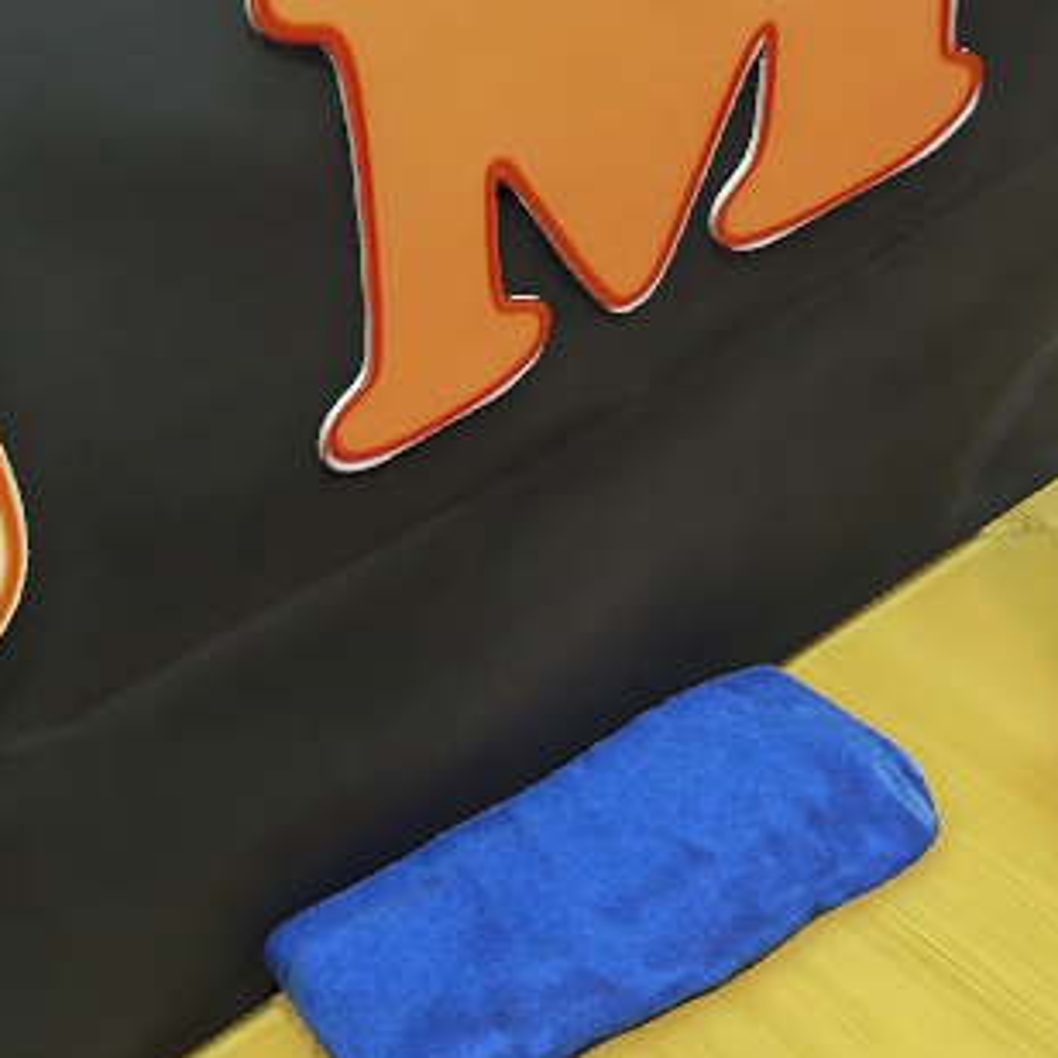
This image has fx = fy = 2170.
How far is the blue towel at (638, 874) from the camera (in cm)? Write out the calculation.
Real span ~ 37.7 cm
Edge pixels: (326, 1056), (880, 735)
Span in the image = sqrt((880 - 326)**2 + (1056 - 735)**2) = 640 px
Distance from the camera = focal length * real span / span in the image = 2170 * 37.7 / 640 = 127.8 cm
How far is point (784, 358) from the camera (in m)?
1.142
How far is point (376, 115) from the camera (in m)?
0.840
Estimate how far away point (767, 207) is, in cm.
101.1
